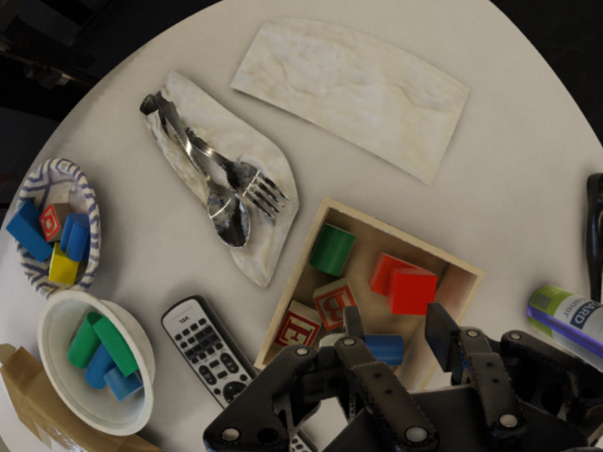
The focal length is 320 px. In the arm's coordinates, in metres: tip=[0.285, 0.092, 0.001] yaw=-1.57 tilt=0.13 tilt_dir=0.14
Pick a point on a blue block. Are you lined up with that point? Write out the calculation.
Blue block: pixel (28, 226)
Where the gripper would land: (374, 287)
Gap right in the image ≈ -0.343 m
Gap up in the image ≈ 0.068 m
Image right, in the arm's axes = (cos(yaw), sin(yaw)) = (cos(-1.57), sin(-1.57)) = (0.001, -1.000)
Image up, in the arm's axes = (-sin(yaw), cos(yaw)) = (1.000, 0.001)
Move = gap right · image right + gap up · image up = -0.343 · (0.001, -1.000) + 0.068 · (1.000, 0.001) = (0.068, 0.343) m
Goal = tip + move = (0.285, 0.092) + (0.068, 0.343) = (0.353, 0.435) m
Distance to move = √(0.068² + 0.343²) = 0.350 m
Lined up (within 0.02 m)? 0.350 ≥ 0.02, so no
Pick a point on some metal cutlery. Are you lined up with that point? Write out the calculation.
Metal cutlery: pixel (232, 234)
Where the gripper would land: (374, 287)
Gap right in the image ≈ -0.115 m
Gap up in the image ≈ 0.043 m
Image right, in the arm's axes = (cos(yaw), sin(yaw)) = (cos(-1.57), sin(-1.57)) = (0.001, -1.000)
Image up, in the arm's axes = (-sin(yaw), cos(yaw)) = (1.000, 0.001)
Move = gap right · image right + gap up · image up = -0.115 · (0.001, -1.000) + 0.043 · (1.000, 0.001) = (0.043, 0.115) m
Goal = tip + move = (0.285, 0.092) + (0.043, 0.115) = (0.328, 0.207) m
Distance to move = √(0.043² + 0.115²) = 0.123 m
Lined up (within 0.02 m)? 0.123 ≥ 0.02, so no
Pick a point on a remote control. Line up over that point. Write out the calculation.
Remote control: pixel (226, 377)
Where the gripper would land: (374, 287)
Gap right in the image ≈ -0.132 m
Gap up in the image ≈ -0.086 m
Image right, in the arm's axes = (cos(yaw), sin(yaw)) = (cos(-1.57), sin(-1.57)) = (0.001, -1.000)
Image up, in the arm's axes = (-sin(yaw), cos(yaw)) = (1.000, 0.001)
Move = gap right · image right + gap up · image up = -0.132 · (0.001, -1.000) + (-0.086) · (1.000, 0.001) = (-0.086, 0.132) m
Goal = tip + move = (0.285, 0.092) + (-0.086, 0.132) = (0.199, 0.224) m
Distance to move = √((-0.086)² + 0.132²) = 0.158 m
Already lined up (within 0.02 m)? 0.158 ≥ 0.02, so no
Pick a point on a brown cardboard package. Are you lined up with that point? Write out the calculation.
Brown cardboard package: pixel (34, 399)
Where the gripper would land: (374, 287)
Gap right in the image ≈ -0.386 m
Gap up in the image ≈ -0.128 m
Image right, in the arm's axes = (cos(yaw), sin(yaw)) = (cos(-1.57), sin(-1.57)) = (0.001, -1.000)
Image up, in the arm's axes = (-sin(yaw), cos(yaw)) = (1.000, 0.001)
Move = gap right · image right + gap up · image up = -0.386 · (0.001, -1.000) + (-0.128) · (1.000, 0.001) = (-0.128, 0.386) m
Goal = tip + move = (0.285, 0.092) + (-0.128, 0.386) = (0.157, 0.478) m
Distance to move = √((-0.128)² + 0.386²) = 0.407 m
Lined up (within 0.02 m)? 0.407 ≥ 0.02, so no
